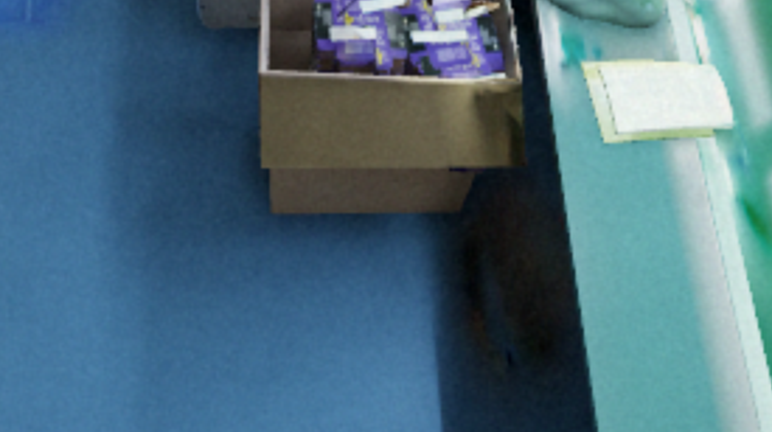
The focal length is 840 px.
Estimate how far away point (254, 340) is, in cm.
216.3
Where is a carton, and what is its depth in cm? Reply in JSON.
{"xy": [366, 113], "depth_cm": 173.8}
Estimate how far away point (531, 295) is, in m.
2.33
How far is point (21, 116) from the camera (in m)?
2.32
